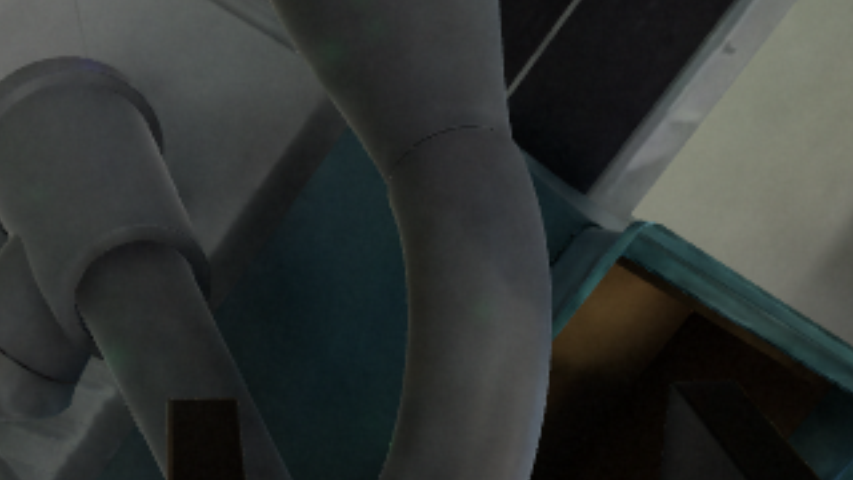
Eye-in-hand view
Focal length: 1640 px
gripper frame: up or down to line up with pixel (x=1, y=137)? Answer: In the gripper's own frame, pointing straight at pixel (x=1, y=137) requires the gripper to move down.
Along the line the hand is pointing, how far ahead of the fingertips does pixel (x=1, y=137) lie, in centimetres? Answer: The fingertips would draw level with pixel (x=1, y=137) after a forward move of 22.8 centimetres.
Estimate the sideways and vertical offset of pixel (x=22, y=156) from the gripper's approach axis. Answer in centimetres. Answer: To center pixel (x=22, y=156) on the tool axis, the gripper moves 6.0 centimetres left and 2.5 centimetres down.
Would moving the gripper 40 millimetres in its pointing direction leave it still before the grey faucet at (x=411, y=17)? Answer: yep
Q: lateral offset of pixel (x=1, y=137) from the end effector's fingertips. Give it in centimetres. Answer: The side offset from the fingertips to pixel (x=1, y=137) works out to 6.6 centimetres left.
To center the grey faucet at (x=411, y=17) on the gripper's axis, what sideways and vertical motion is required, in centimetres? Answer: Aligning the claw with the grey faucet at (x=411, y=17) in the end effector's frame takes 0.8 centimetres right and 3.2 centimetres up.
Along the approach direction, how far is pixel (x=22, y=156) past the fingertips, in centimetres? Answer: The approach-axis offset between the TCP and pixel (x=22, y=156) is 21.4 centimetres.
